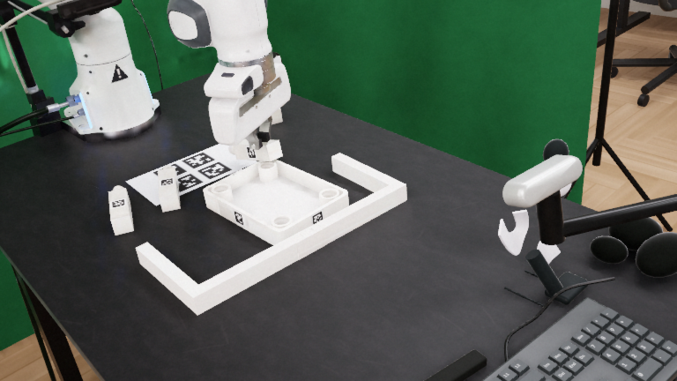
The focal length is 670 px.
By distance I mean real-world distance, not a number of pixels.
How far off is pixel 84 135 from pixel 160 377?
75.5cm

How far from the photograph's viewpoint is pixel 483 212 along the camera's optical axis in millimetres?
1040

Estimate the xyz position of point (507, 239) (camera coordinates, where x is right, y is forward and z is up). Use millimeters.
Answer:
(205, 815, -59)

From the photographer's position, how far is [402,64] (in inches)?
83.28

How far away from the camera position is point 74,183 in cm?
125.3

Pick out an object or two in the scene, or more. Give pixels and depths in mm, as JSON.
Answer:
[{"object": "long black bar", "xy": [464, 369], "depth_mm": 745}, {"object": "white desk leg", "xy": [117, 206], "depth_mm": 1101}]

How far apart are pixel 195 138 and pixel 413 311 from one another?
0.701 meters

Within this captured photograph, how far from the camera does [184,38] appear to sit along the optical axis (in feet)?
3.517

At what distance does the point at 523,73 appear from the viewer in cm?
200.9

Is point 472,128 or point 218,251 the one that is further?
point 472,128

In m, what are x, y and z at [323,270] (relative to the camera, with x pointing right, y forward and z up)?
(-0.022, 0.951, -0.113)

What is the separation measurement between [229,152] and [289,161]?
115 mm

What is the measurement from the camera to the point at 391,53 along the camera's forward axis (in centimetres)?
210.5

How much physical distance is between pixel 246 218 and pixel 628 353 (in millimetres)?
570

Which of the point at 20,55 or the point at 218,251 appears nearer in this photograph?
the point at 218,251

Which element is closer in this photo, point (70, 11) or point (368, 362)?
point (368, 362)

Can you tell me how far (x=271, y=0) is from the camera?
2.073 m

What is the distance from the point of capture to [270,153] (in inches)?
46.04
